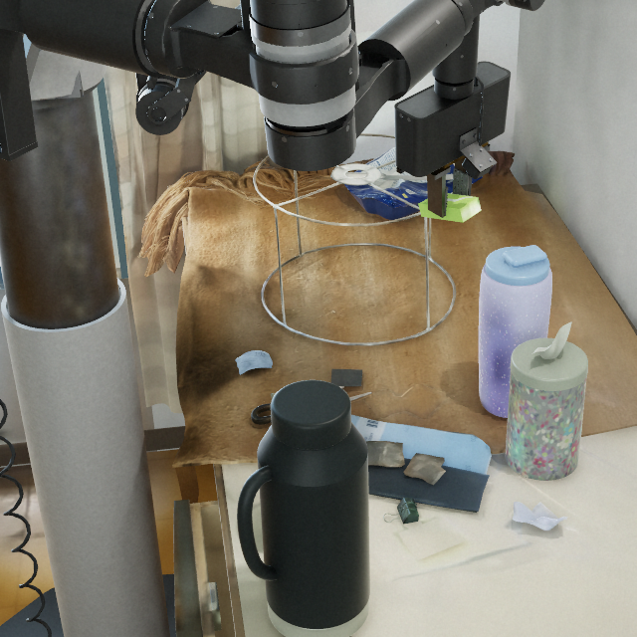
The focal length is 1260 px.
Question: how far between the surface at [346, 107] and the dark green binder clip at [406, 510]
(A) 71 centimeters (B) 104 centimeters
Answer: (A) 71 centimeters

Question: Which one's further back, the green box at [466, 208] or the surface at [9, 223]?
(A) the green box at [466, 208] (B) the surface at [9, 223]
Answer: (B) the surface at [9, 223]

Question: Let me know the depth of the dark grey sandpaper rectangle at [343, 380].
(A) 183 centimeters (B) 88 centimeters
Answer: (A) 183 centimeters

Question: How far do you reckon the green box at [466, 208] is from the black thermos at [321, 488]?
(A) 73 centimeters (B) 9 centimeters (C) 37 centimeters (D) 19 centimeters
Answer: (C) 37 centimeters

Question: Judging from the image, how far is the surface at [511, 352] from the dark grey sandpaper rectangle at [343, 380]?
(A) 15 centimeters (B) 48 centimeters (C) 27 centimeters
Answer: (C) 27 centimeters

Question: Would you say the black thermos at [321, 488] sits under 270 centimeters away from the camera?
(A) Yes (B) No
Answer: (A) Yes

Question: Guess how far the dark green binder clip at [406, 510] is from the lens.
(A) 158 centimeters (B) 99 centimeters (C) 62 centimeters
Answer: (A) 158 centimeters

Question: Judging from the image, how far is the surface at [49, 47] from the surface at [131, 148]?
(A) 133 centimeters (B) 95 centimeters
Answer: (A) 133 centimeters

